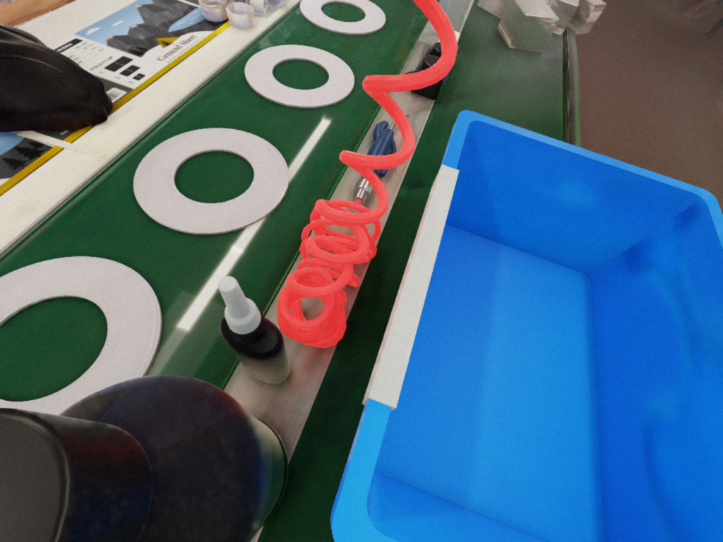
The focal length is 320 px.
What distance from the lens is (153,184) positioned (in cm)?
41.9

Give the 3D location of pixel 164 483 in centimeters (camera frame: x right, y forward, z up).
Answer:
(-5.9, 9.5, -6.3)

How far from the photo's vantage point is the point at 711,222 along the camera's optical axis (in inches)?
9.30

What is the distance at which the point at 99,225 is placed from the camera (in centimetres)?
38.3

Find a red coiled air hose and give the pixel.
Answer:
(303, 280)

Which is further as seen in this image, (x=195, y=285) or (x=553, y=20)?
(x=553, y=20)

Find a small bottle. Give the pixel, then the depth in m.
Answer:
(264, 344), 0.233 m

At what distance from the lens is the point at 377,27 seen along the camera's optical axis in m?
0.725

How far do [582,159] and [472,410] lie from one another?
0.714 ft

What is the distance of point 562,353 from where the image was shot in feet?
0.915

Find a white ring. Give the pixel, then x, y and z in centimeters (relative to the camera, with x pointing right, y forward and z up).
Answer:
(258, 75), at (-18.4, 57.0, 34.9)

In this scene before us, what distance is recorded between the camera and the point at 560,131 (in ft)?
2.020

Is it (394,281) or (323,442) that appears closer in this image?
(323,442)

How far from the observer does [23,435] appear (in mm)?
62

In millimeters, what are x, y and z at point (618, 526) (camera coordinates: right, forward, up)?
(169, 209, -168)

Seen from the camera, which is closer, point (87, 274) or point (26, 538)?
point (26, 538)

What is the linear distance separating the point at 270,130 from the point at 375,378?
0.479 metres

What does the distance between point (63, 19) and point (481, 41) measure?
2.809 feet

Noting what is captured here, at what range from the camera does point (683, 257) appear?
24.4 centimetres

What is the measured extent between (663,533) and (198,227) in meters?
0.480
